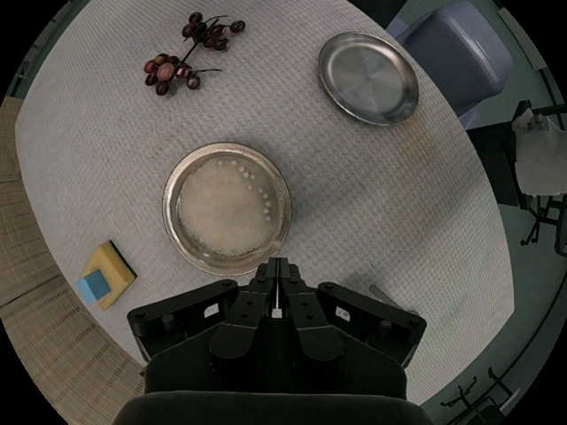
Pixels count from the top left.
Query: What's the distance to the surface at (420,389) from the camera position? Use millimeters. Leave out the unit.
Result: 306
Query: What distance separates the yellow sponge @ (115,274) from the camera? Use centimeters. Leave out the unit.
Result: 21.4
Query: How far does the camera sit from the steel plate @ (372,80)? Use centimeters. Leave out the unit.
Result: 21.1
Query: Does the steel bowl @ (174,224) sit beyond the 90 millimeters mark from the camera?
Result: Yes
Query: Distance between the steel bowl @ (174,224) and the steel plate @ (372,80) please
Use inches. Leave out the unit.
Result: 11.5
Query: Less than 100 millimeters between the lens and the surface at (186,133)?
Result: No
